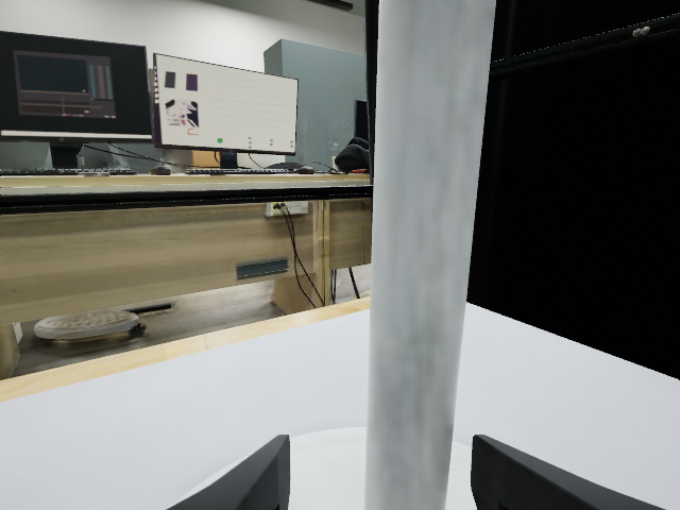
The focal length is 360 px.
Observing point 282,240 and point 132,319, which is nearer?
point 282,240

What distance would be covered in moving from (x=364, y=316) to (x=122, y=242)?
3.549 ft

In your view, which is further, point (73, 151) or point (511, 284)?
point (73, 151)

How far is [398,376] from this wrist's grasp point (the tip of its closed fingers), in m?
0.033

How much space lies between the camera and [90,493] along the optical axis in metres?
0.174

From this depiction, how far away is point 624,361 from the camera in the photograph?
0.964 feet

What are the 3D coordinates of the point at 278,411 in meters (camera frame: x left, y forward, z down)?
(0.040, 0.233, 0.102)

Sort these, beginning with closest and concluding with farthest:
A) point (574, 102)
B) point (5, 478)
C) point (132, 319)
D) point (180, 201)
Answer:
1. point (5, 478)
2. point (180, 201)
3. point (574, 102)
4. point (132, 319)

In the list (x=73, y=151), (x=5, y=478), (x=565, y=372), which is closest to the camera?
(x=5, y=478)

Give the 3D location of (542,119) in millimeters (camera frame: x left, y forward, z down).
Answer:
(-620, 1093, -415)

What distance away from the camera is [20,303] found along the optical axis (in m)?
1.060

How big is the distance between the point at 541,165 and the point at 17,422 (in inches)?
50.08

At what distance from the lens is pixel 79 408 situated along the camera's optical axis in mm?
236

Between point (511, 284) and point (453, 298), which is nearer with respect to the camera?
point (453, 298)

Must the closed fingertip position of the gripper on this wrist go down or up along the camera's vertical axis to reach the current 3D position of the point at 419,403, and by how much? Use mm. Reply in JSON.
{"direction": "up", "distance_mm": 21}

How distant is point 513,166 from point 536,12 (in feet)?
1.506

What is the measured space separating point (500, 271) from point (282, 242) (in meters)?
0.851

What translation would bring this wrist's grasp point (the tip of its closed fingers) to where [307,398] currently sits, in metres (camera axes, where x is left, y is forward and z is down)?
(0.032, 0.159, 0.050)

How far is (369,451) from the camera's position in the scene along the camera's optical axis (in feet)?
0.256

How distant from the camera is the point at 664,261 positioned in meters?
0.903

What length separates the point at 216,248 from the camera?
4.371ft

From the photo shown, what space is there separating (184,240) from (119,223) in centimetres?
20.3

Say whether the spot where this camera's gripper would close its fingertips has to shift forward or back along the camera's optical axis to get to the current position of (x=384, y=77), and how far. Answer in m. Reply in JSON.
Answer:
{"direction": "back", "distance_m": 0.027}

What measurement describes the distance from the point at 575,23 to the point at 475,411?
3.921ft

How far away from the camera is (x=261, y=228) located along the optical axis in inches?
55.61

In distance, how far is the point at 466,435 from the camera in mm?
213

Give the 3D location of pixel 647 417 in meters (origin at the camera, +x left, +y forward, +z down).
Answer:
(-0.197, 0.228, 0.104)
